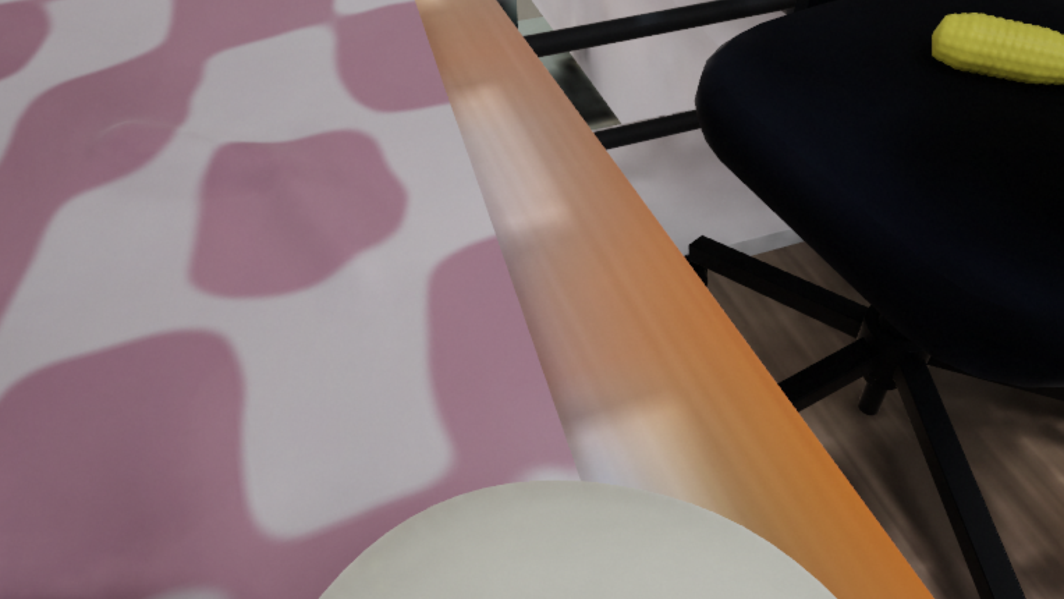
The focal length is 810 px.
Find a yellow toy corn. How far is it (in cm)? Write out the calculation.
Location: (997, 55)
Edges: (1016, 80), (1027, 23)
Size in pixels = √((1027 − 1016)² + (80 − 23)²) = 58 px
True size ≈ 5.2 cm
Depth = focal length × true size ÷ size in pixels = 810 × 5.2 ÷ 58 = 72.6 cm
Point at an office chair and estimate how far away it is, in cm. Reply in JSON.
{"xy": [814, 100], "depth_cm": 77.8}
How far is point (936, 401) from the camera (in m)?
0.97
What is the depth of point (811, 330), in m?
1.25
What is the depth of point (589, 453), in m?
0.22
